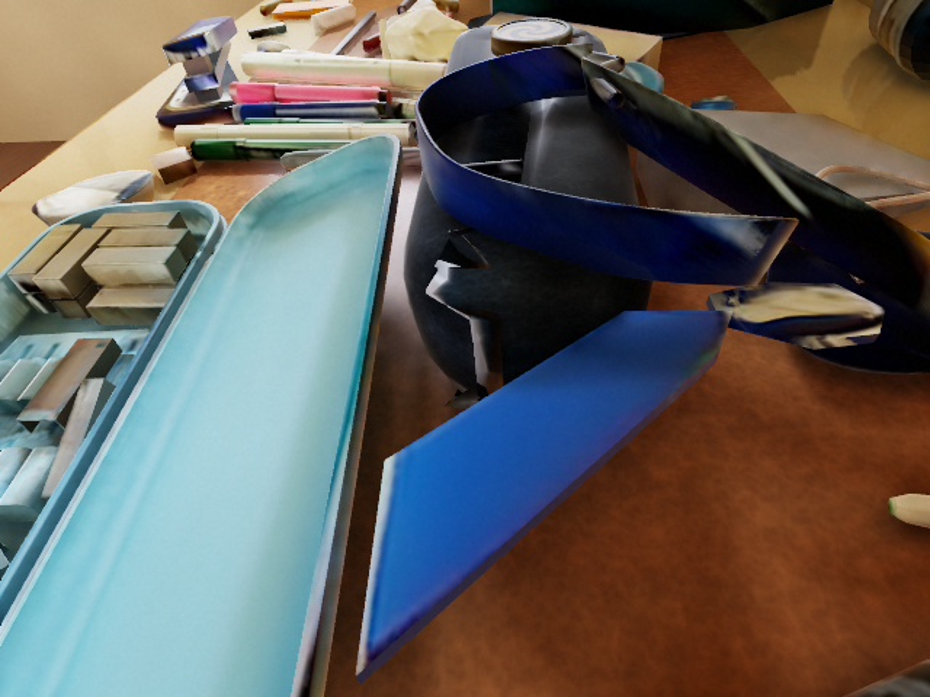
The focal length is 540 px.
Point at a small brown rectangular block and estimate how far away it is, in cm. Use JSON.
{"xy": [64, 379], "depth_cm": 16.1}
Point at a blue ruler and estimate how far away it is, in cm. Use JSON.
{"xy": [586, 414], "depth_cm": 10.0}
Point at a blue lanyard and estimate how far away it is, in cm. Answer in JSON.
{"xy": [658, 241], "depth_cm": 10.9}
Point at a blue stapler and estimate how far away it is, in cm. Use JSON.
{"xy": [193, 42], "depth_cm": 32.4}
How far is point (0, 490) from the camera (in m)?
0.143
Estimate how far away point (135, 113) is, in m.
0.369
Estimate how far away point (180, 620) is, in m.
0.103
